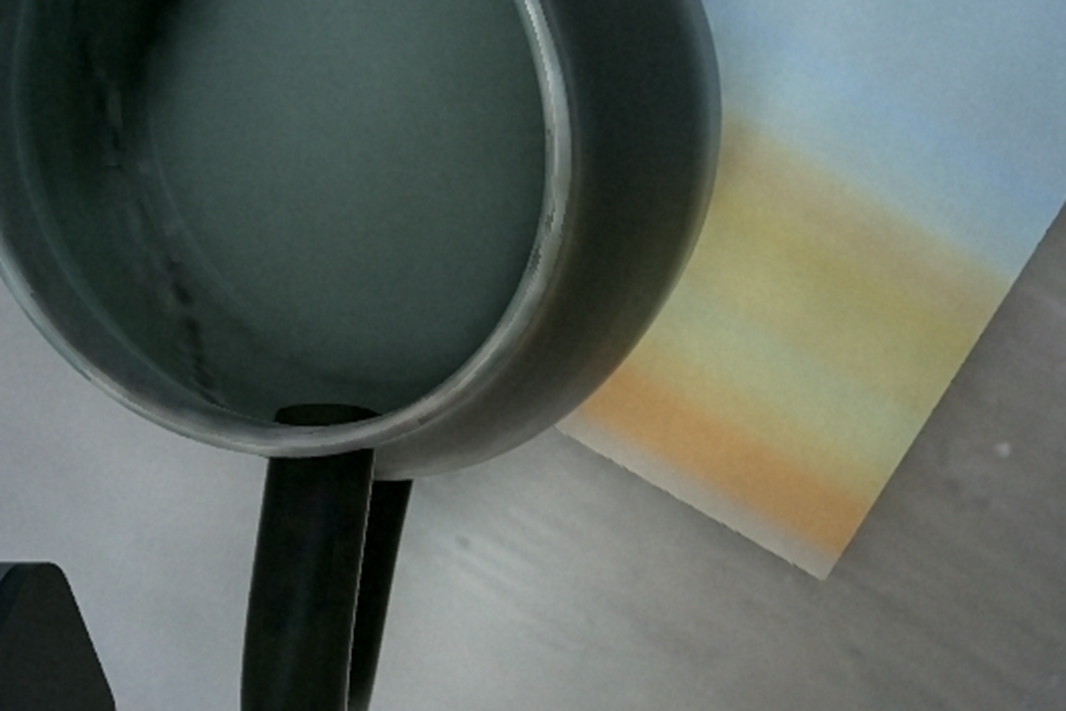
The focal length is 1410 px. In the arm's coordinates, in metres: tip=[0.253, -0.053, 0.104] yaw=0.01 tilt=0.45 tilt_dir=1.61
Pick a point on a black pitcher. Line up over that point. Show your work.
Black pitcher: pixel (548, 158)
Where the gripper would land: (682, 324)
Offset right in the image ≈ -0.012 m
Offset up in the image ≈ 0.030 m
Image right, in the arm's axes = (cos(yaw), sin(yaw)) = (cos(0.01), sin(0.01)) = (1.000, 0.010)
Image up, in the arm's axes = (-sin(yaw), cos(yaw)) = (-0.010, 1.000)
Move = offset right × image right + offset up × image up = -0.012 × (1.000, 0.010) + 0.030 × (-0.010, 1.000) = (-0.012, 0.030) m
Target = tip + move = (0.253, -0.053) + (-0.012, 0.030) = (0.241, -0.023) m
Length of the move = √((-0.012)² + 0.030²) = 0.032 m
Lined up before the move (within 0.02 m)? 0.032 ≥ 0.02, so no
